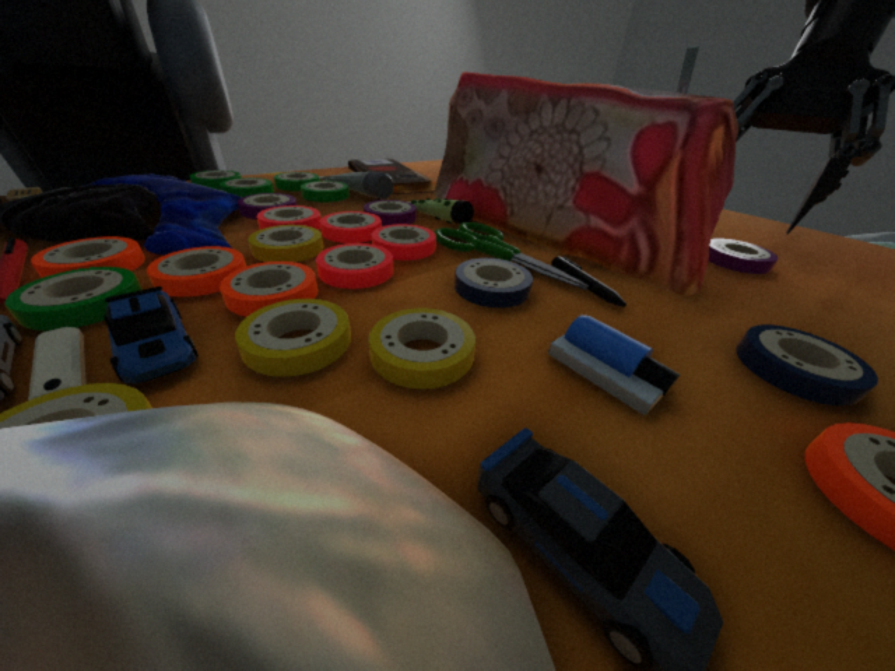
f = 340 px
Query: For a 120 millimeters opening, is the yellow tape roll at column 450, row 364 narrow enough? Yes or no?
Result: Yes.
Query: Distance from the navy tape roll at column 504, row 290 to the purple tape roll at column 722, row 252?
Result: 216 millimeters.
Query: Which of the purple tape roll at column 722, row 252 and the navy tape roll at column 504, row 290 is at the front, depth-wise?
Result: The navy tape roll.
Query: At what distance from the camera does the orange tape roll at column 41, row 262 appear?
Result: 210 millimeters.
Query: how far the orange tape roll at column 41, row 262 from the toy car at column 513, row 478
Result: 301 millimeters.
